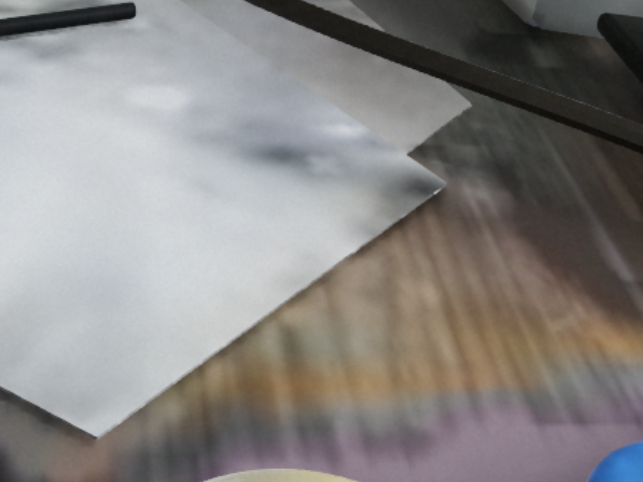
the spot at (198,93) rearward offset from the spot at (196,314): 8 centimetres
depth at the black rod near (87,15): 37 centimetres
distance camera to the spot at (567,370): 29 centimetres
